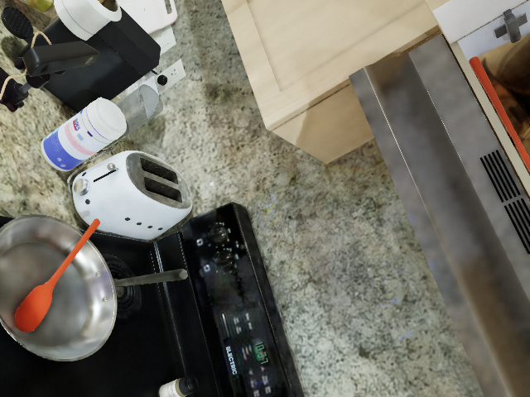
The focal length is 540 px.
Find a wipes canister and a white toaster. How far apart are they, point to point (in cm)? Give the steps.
Wipes canister: pixel (105, 129), depth ~ 131.6 cm
White toaster: pixel (127, 207), depth ~ 134.7 cm
Gap in the image plane ~ 19.4 cm
Depth gap = 134.7 - 131.6 = 3.1 cm
Straight-line distance = sqrt(gap in the image plane**2 + depth gap**2) = sqrt(19.4**2 + 3.1**2) = 19.6 cm
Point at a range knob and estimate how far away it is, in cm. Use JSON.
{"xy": [218, 232], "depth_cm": 136.5}
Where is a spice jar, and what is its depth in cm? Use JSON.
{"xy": [172, 390], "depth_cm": 124.6}
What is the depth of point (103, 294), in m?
1.22
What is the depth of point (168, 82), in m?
1.70
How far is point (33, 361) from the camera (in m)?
1.04
